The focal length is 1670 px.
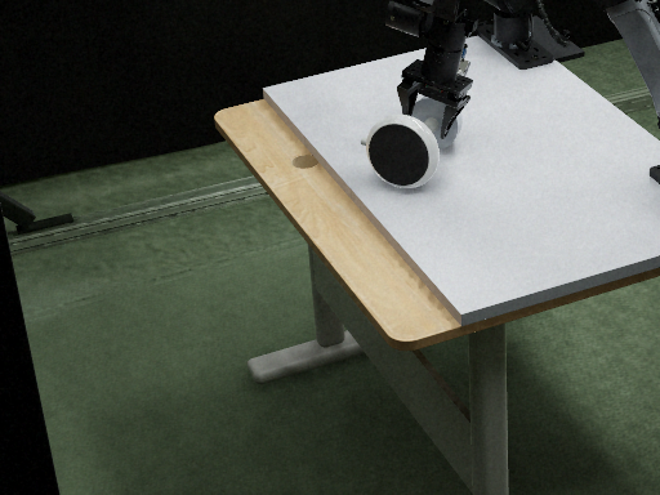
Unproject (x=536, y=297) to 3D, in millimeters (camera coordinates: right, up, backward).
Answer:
(294, -70, -2362)

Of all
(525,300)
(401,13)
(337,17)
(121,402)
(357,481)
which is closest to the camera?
(525,300)

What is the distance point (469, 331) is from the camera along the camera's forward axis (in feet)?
7.702

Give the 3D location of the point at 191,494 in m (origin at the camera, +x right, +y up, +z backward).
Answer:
(-0.243, -0.433, -2.918)

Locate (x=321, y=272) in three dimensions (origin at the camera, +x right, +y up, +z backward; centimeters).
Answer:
(-1.5, -4.6, -306.7)

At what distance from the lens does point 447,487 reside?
2.885 meters

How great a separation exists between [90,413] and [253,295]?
0.470 meters

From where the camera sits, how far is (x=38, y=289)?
11.537 ft

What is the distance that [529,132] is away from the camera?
9.050 feet

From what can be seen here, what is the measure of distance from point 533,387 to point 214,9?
122.4 cm

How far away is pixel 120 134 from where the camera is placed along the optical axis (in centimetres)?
391.7

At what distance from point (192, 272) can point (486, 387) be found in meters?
1.193

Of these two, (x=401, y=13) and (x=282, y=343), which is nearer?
(x=401, y=13)

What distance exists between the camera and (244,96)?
3.954 metres

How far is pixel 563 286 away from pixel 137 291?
1.331 m

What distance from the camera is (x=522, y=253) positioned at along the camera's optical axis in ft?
8.024

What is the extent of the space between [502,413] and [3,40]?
171.6 cm

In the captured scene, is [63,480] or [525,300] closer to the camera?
[525,300]

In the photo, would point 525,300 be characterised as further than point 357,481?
No

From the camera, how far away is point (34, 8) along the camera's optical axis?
144.75 inches

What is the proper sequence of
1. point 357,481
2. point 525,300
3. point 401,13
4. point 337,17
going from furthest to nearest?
point 337,17, point 357,481, point 401,13, point 525,300

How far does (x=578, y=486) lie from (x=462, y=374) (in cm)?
38.4

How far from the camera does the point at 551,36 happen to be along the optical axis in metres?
3.056
